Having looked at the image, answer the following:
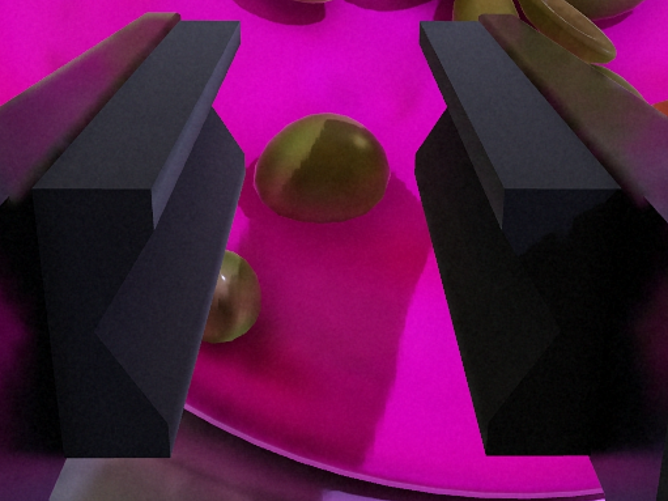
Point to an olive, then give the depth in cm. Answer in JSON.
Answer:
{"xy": [341, 189], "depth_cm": 14.0}

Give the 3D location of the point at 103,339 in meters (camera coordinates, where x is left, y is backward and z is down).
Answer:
(0.016, -0.068, 0.006)

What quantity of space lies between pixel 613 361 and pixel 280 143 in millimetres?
83

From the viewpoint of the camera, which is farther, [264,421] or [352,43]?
[352,43]

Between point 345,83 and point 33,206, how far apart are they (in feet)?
0.322

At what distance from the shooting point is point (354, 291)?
0.459 ft

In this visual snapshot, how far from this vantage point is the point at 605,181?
0.065 meters

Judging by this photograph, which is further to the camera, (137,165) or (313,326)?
(313,326)

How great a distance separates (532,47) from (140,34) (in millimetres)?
42

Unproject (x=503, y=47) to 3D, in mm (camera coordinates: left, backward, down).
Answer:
(-18, -108, -22)

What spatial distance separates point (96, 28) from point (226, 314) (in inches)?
2.34

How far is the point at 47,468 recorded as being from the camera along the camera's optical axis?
6.7cm

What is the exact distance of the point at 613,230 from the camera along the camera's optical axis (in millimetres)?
65

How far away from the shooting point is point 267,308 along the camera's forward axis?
5.34 inches

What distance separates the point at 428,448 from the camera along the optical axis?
125mm

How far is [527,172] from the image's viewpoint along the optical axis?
0.220 feet

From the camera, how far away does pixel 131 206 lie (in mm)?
64

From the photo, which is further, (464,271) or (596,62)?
(596,62)
